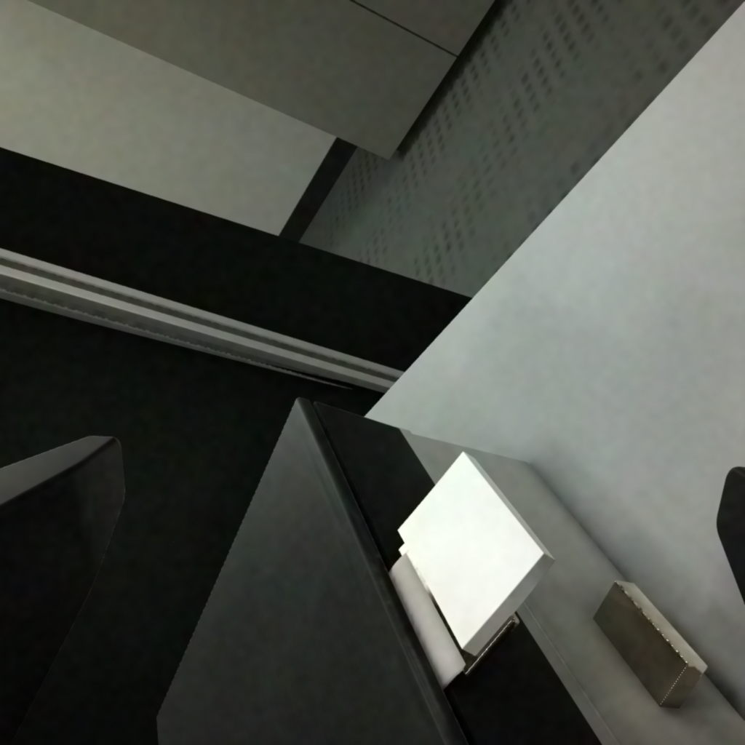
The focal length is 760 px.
Input: fingertips—the spot at (x=437, y=703) distance?
1: 43 mm
2: 87 mm
3: 22 mm
4: 175 mm
Output: 2
Input: What left/right and up/down correction puts the spot at (x=346, y=741) dead ahead of the jaws?
1: left: 15 mm; up: 109 mm
2: left: 15 mm; down: 109 mm
Output: 2
Input: fingers to the spot at (x=428, y=465) how far
1: 66 mm
2: 192 mm
3: 112 mm
4: 38 mm
Output: 2
